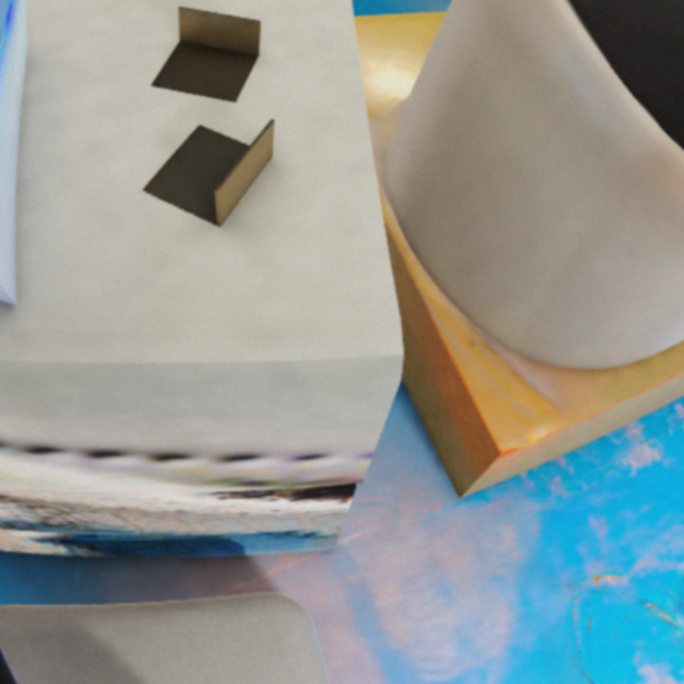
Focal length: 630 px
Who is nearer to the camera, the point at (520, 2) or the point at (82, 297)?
The point at (82, 297)
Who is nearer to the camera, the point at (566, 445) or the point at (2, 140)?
The point at (2, 140)
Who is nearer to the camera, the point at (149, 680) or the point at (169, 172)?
The point at (169, 172)
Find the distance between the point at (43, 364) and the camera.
15.3 in
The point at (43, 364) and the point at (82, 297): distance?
2.0 in
